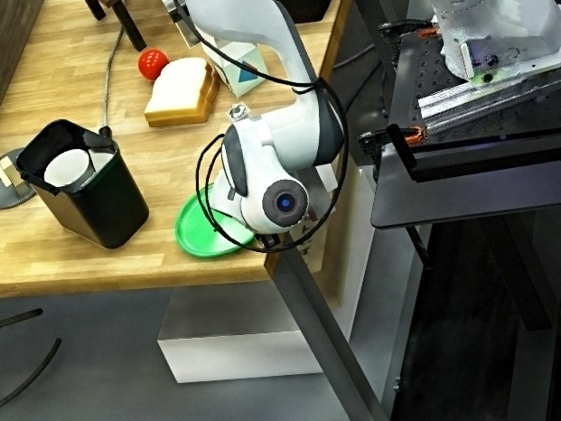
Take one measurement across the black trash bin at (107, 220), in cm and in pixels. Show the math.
Real size: about 24.7 cm
Edge pixels: (42, 129), (133, 235)
Size in pixels = sqrt((133 - 42)^2 + (235 - 129)^2) = 140 px
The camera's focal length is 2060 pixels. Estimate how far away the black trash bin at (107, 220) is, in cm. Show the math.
Depth = focal length * real size / size in pixels = 2060 * 24.7 / 140 = 363.4 cm
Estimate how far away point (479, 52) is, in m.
3.321
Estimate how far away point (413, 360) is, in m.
4.075
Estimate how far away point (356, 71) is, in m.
4.716
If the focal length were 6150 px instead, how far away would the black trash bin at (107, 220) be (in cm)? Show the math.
Depth = focal length * real size / size in pixels = 6150 * 24.7 / 140 = 1085.0 cm
